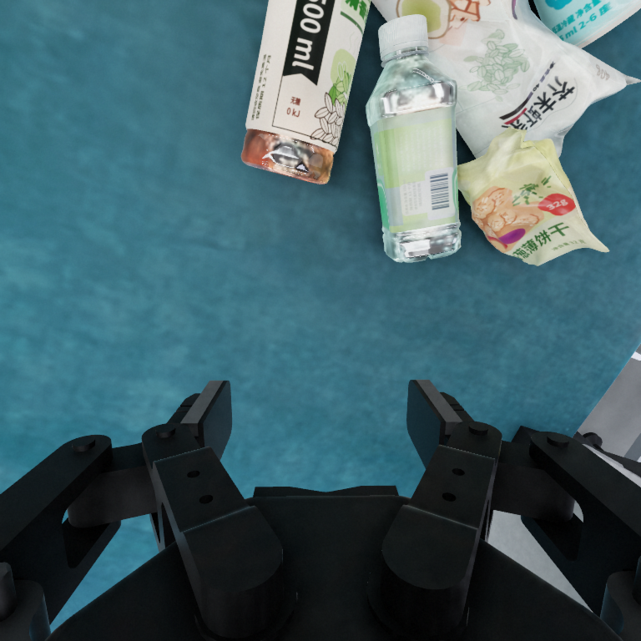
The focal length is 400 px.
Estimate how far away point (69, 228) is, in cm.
34.1
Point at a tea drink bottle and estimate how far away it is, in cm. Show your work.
Location: (282, 135)
Opposite edges: (255, 71), (349, 93)
Apparent size = √((349 − 255)² + (93 − 71)²) = 97 px
True size ≈ 6.4 cm
Distance = focal length × true size ÷ apparent size = 400 × 6.4 ÷ 97 = 26.4 cm
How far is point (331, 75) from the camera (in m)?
0.254
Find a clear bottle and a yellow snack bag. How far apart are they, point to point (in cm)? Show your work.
Clear bottle: at (426, 179), depth ≈ 28.2 cm
Yellow snack bag: at (513, 181), depth ≈ 27.1 cm
Offset across the image ≈ 5.6 cm
Depth offset = 28.2 − 27.1 = 1.1 cm
Total distance = √(offset across the image² + depth offset²) = √(5.6² + 1.1²) = 5.7 cm
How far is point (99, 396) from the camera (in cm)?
39.3
